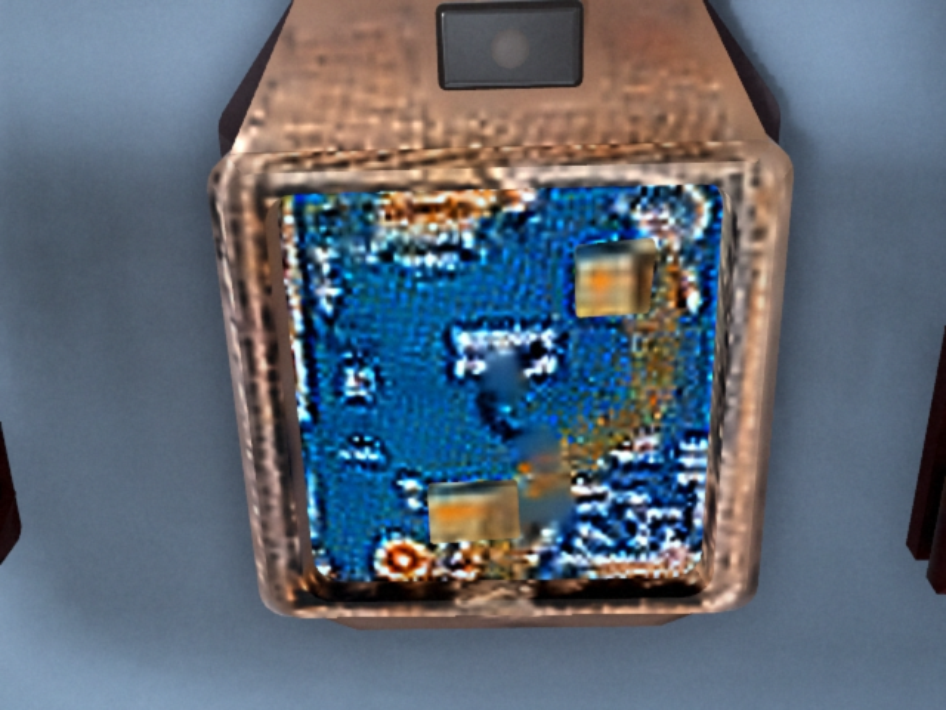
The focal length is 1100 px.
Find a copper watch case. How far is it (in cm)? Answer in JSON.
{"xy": [566, 172], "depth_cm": 7.5}
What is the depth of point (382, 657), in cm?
10.5
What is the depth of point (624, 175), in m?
0.075
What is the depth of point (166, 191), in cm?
8.7
